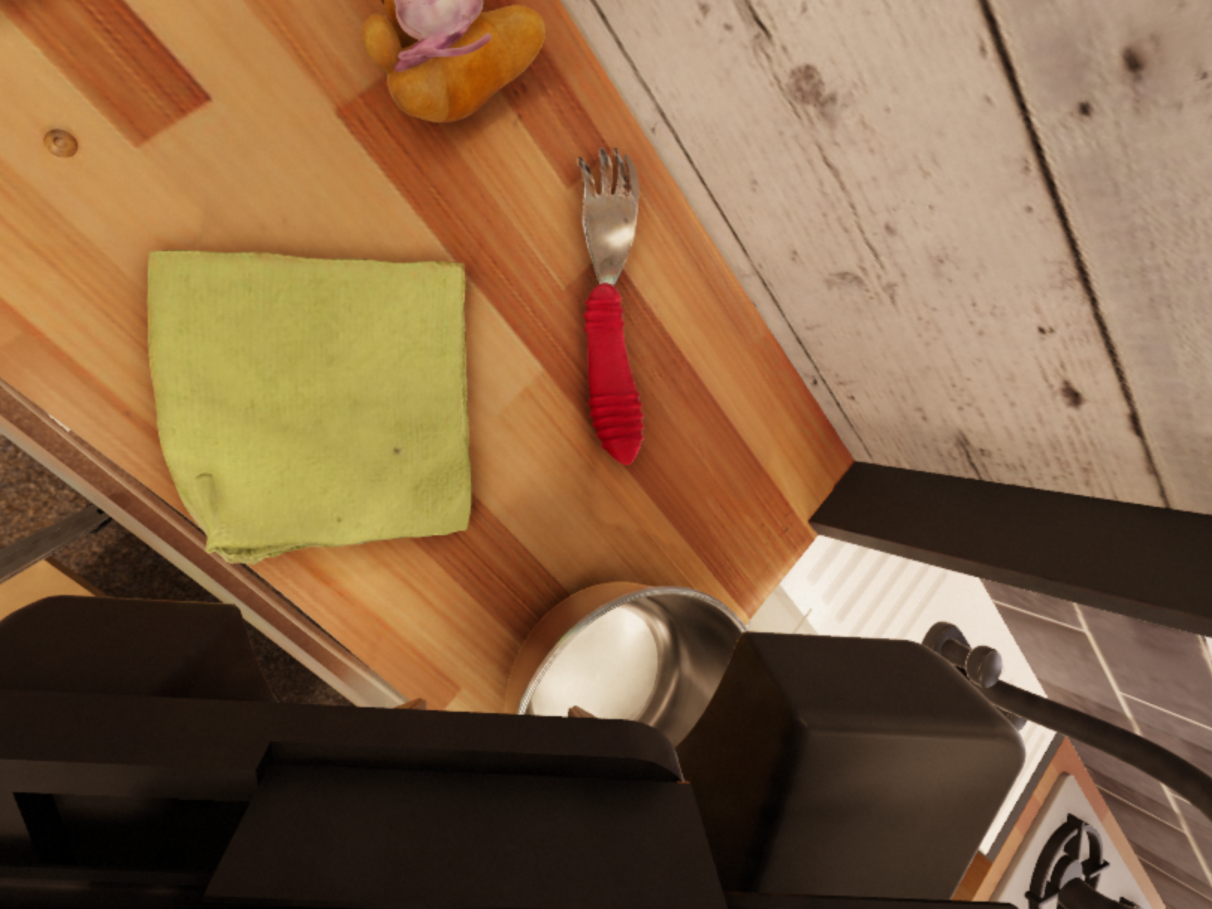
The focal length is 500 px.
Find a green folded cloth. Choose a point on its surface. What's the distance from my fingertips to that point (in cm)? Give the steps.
Where the fingertips would meet: pixel (497, 716), depth: about 14.4 cm
Green folded cloth: pixel (347, 434), depth: about 18.1 cm
Ahead = object depth - fingertip depth = 18.1 - 14.4 = 3.7 cm
Right of the fingertips: about -5.7 cm
Down from the fingertips: about -8.0 cm
Total distance = sqrt(ahead^2 + right^2 + down^2) = sqrt(3.7^2 + (-5.7)^2 + (-8.0)^2) = 10.5 cm
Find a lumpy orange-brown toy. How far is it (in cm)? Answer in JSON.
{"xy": [455, 41], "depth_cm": 16.3}
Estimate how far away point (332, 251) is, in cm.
18.4
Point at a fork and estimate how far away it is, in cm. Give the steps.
Position in the image: (616, 239)
Opposite edges: (607, 154), (619, 461)
Apparent size = sqrt((619 - 607)^2 + (461 - 154)^2) = 307 px
Real size: about 13.2 cm
Distance from the camera = focal length * real size / apparent size = 500 * 13.2 / 307 = 21.5 cm
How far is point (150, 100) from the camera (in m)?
0.16
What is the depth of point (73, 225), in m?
0.16
